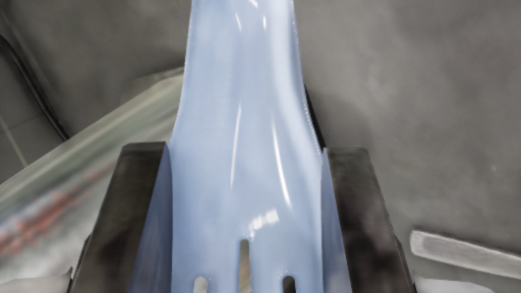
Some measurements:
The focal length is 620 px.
The axial distance from the jaws to the silver knife at (461, 257) is 177 mm.
For alignment with the silver knife at (461, 257), the direction of travel is right.
